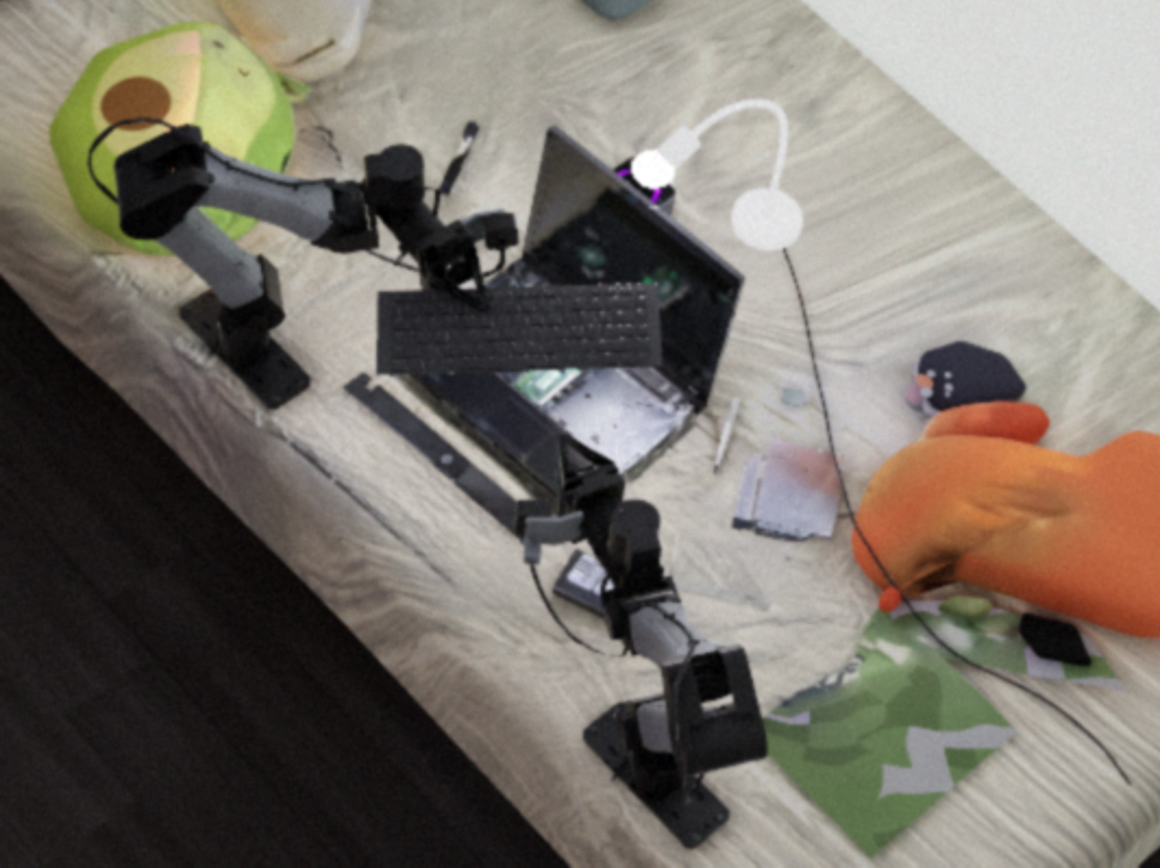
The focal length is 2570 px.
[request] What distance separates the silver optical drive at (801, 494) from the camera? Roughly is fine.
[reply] about 3.3 m
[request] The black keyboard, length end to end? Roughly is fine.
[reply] about 0.3 m
